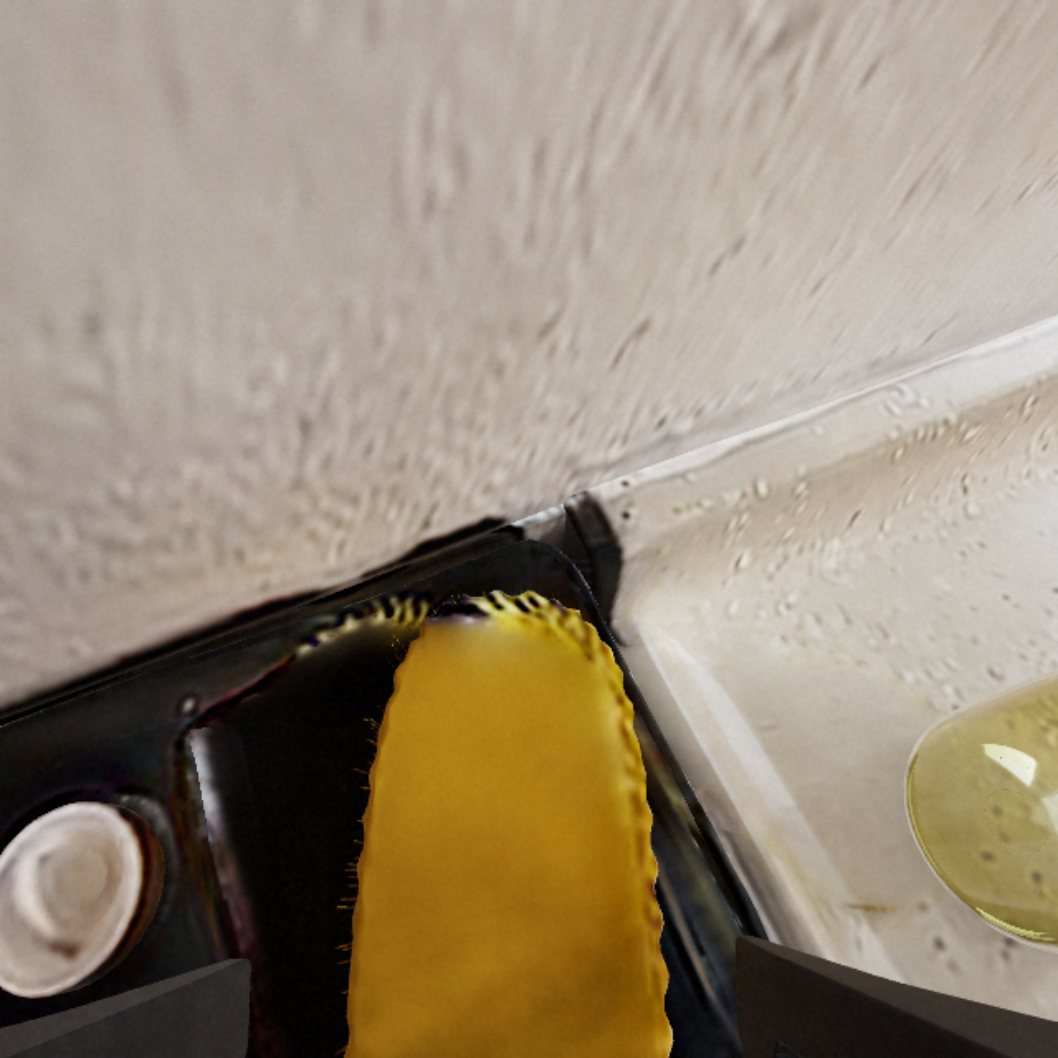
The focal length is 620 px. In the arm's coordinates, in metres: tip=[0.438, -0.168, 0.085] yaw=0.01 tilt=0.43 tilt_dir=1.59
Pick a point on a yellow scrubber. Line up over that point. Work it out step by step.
Yellow scrubber: at (552, 883)
Spot straight below the gripper: (498, 978)
Gap right in the picture ≈ 0.009 m
Gap up in the picture ≈ 0.015 m
Picture right, in the arm's axes = (cos(yaw), sin(yaw)) = (cos(0.01), sin(0.01)) = (1.000, 0.010)
Picture up, in the arm's axes = (-sin(yaw), cos(yaw)) = (-0.010, 1.000)
Move = gap right · picture right + gap up · picture up = 0.009 · (1.000, 0.010) + 0.015 · (-0.010, 1.000) = (0.009, 0.015) m
Target = tip + move = (0.438, -0.168) + (0.009, 0.015) = (0.447, -0.153) m
Distance to move = √(0.009² + 0.015²) = 0.017 m
Lined up before moving (within 0.02 m)? 0.017 < 0.02, so yes
